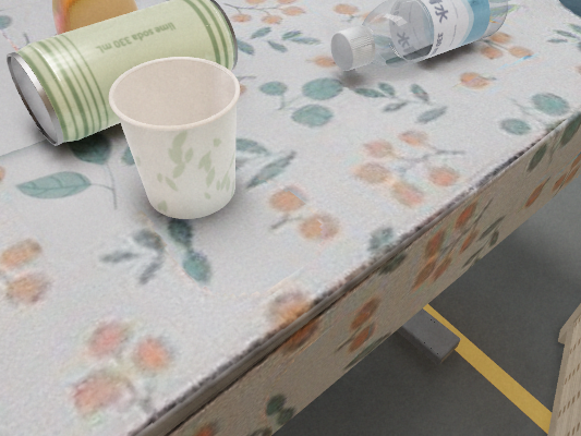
Estimate, in the real 3D scene, the distance from the paper cup near (202, 97) to the spot at pixel (383, 103). Tell me briefly. The paper cup near (202, 97) and the spot at pixel (383, 103) are 6.0 inches apart.
What distance is the paper cup near (202, 97) from the camera at? Tell me briefly. The distance between the lens and the paper cup near (202, 97) is 12.9 inches.
i need the depth for the spot at pixel (383, 103)
Tell me briefly. The estimated depth of the spot at pixel (383, 103) from the camera is 16.2 inches.
